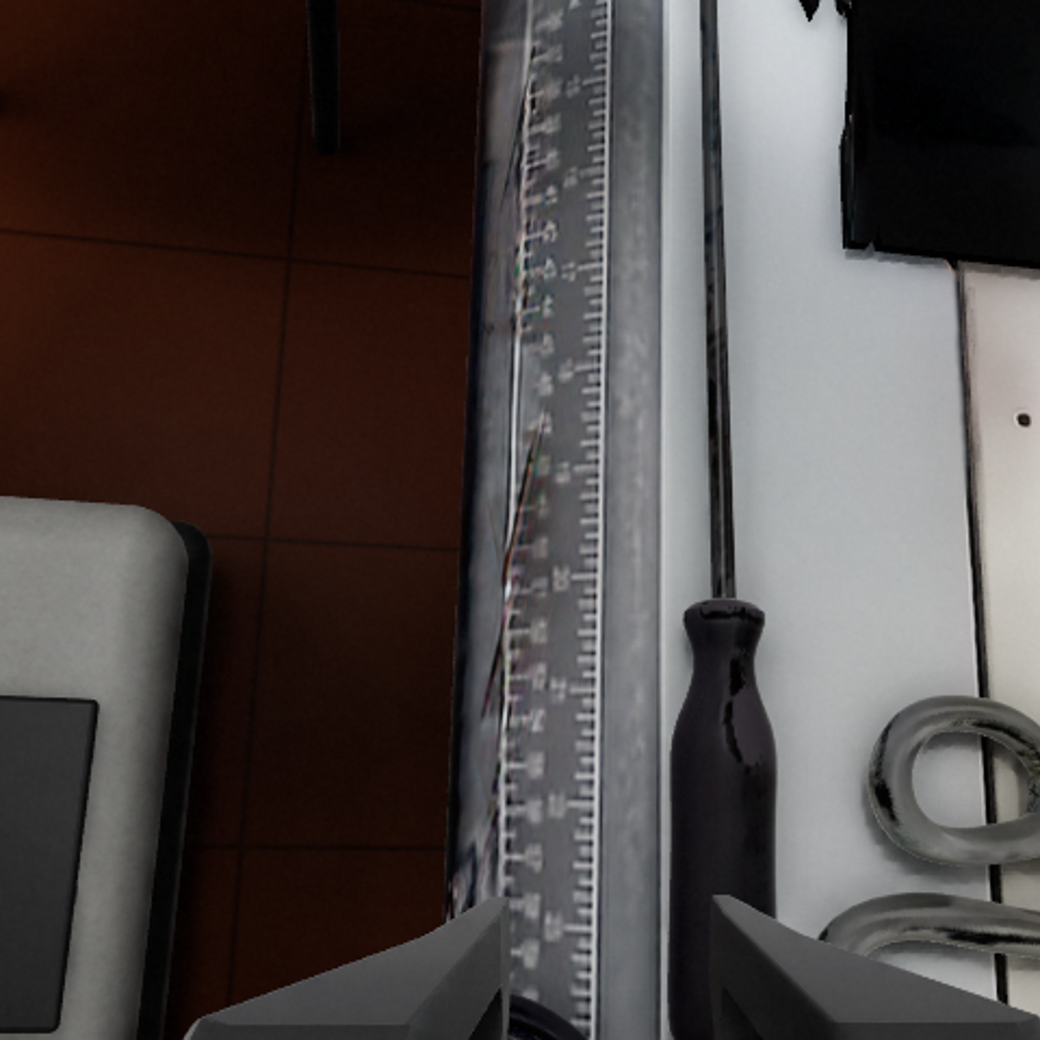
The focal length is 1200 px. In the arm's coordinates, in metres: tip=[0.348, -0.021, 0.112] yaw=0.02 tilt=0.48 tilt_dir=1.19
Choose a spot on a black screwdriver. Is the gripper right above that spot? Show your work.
Black screwdriver: pixel (737, 820)
Where the gripper would land: (521, 891)
Gap right in the picture ~ 0.039 m
Gap up in the picture ~ 0.015 m
Picture right, in the arm's axes = (cos(yaw), sin(yaw)) = (cos(0.02), sin(0.02)) = (1.000, 0.020)
Picture up, in the arm's axes = (-sin(yaw), cos(yaw)) = (-0.020, 1.000)
Move = gap right * picture right + gap up * picture up = 0.039 * (1.000, 0.020) + 0.015 * (-0.020, 1.000) = (0.039, 0.016) m
Goal = tip + move = (0.348, -0.021) + (0.039, 0.016) = (0.387, -0.005) m
Distance to move = sqrt(0.039**2 + 0.016**2) = 0.042 m
Lined up (within 0.02 m)? 0.042 >= 0.02, so no
